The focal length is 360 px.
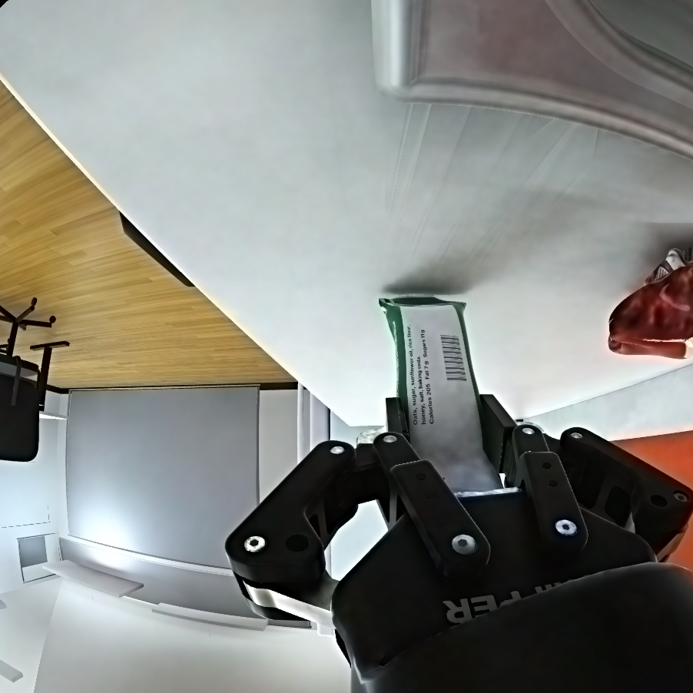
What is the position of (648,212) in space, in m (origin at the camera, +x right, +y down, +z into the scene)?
(0.137, -0.067, 0.118)

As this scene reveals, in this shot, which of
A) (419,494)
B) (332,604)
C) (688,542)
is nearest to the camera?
(332,604)

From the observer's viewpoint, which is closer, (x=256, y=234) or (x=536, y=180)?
(x=536, y=180)

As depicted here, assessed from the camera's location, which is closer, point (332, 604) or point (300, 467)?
point (332, 604)

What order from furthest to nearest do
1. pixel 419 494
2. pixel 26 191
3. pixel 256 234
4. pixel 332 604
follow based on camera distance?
pixel 26 191, pixel 256 234, pixel 419 494, pixel 332 604

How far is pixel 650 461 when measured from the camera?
48.0cm

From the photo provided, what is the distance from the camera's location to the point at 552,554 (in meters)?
0.061

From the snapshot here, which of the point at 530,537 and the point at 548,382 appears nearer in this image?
the point at 530,537

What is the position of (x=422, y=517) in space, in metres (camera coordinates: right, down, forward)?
(0.017, 0.039, 0.076)

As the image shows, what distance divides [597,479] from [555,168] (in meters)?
0.117

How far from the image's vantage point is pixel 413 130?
103mm

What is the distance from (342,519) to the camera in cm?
11.2

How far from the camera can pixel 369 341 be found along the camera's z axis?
317 mm

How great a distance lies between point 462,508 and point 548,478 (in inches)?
1.13

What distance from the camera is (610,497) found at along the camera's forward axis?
0.304ft

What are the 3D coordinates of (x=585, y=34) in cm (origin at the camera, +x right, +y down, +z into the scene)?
(5.7, -8.2, 5.3)

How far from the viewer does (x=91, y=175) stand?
10.8cm

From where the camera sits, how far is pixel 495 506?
0.278 feet

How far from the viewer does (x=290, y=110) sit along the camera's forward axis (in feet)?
0.312

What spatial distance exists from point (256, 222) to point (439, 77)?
3.91 inches

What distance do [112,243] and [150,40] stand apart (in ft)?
6.133

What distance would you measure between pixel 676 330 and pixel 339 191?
17.5 centimetres

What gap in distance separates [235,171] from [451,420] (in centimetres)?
13.3
